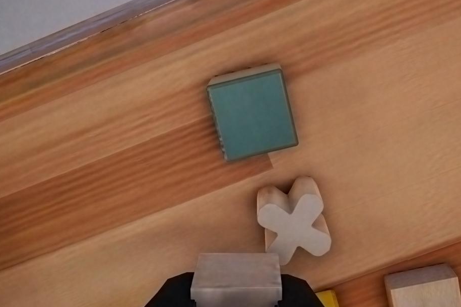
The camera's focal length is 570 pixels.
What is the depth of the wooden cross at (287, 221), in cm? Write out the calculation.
Physical size: about 2.3 cm
Endpoints: (264, 227), (321, 213)
Apparent size = sqrt((321 - 264)^2 + (227 - 213)^2) = 59 px
Depth = focal length * physical size / apparent size = 570 * 2.3 / 59 = 22.2 cm
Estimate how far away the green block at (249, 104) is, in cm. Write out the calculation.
Physical size: about 3.4 cm
Endpoints: (241, 70), (261, 154)
Apparent size = sqrt((261 - 241)^2 + (154 - 70)^2) = 86 px
Depth = focal length * physical size / apparent size = 570 * 3.4 / 86 = 22.5 cm
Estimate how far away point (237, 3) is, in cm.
22.9
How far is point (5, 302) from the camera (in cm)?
26.1
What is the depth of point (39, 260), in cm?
25.6
